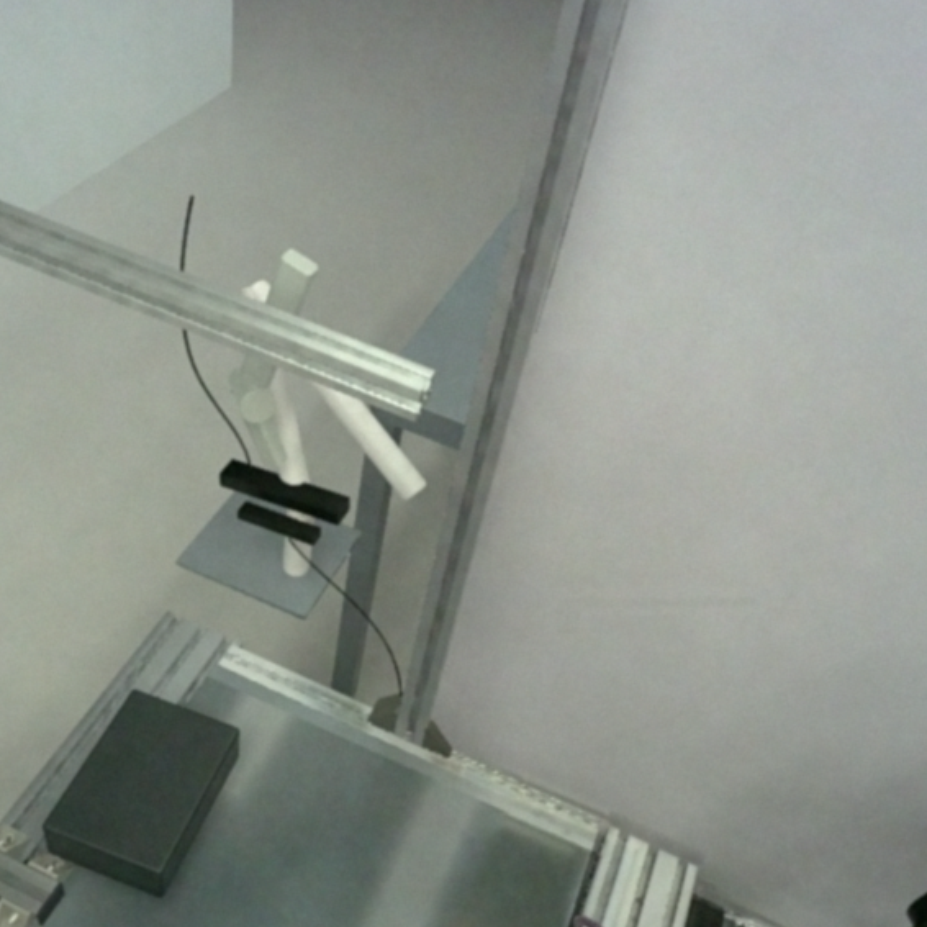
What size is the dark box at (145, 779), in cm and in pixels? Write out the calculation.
Physical span ≈ 15.5 cm
Opposite edges: (96, 872), (185, 707)
Span in the image = √((185 - 96)² + (872 - 707)²) = 187 px
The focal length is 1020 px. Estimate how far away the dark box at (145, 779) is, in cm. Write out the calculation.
Depth = focal length × physical span / span in the image = 1020 × 15.5 / 187 = 84.5 cm
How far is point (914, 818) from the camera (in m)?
0.825
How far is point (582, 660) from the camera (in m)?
0.859
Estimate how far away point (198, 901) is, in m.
0.862
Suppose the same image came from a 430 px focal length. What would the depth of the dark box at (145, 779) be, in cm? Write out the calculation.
Depth = focal length × physical span / span in the image = 430 × 15.5 / 187 = 35.6 cm
